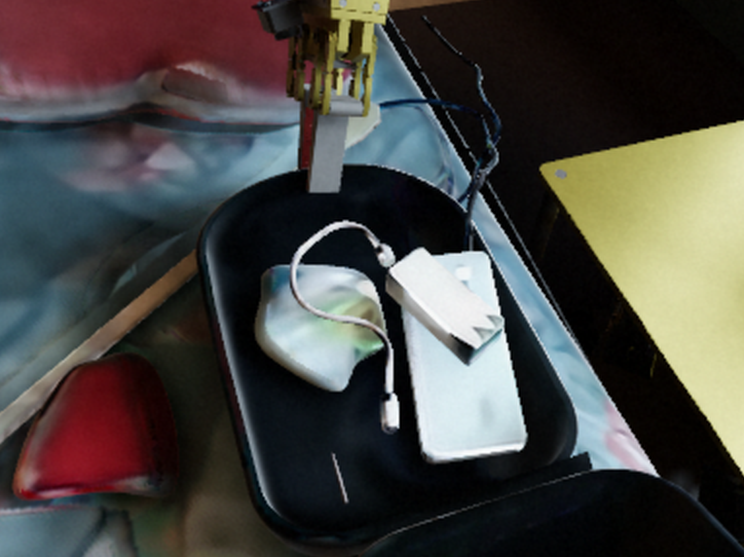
1. With the gripper opened to 120 mm, will the dark red rounded block @ [115, 406] fit between the fingers? (Y/N)
Y
2. How far apart, point to point, are the dark cable @ [474, 195] and the white power bank @ [468, 419]?
~164 mm
3. What is the depth value of the white power bank @ [468, 419]?
~427 mm
4. What's the spatial distance between the small translucent packet @ [330, 361] and the white adapter @ [462, 306]?
~86 mm
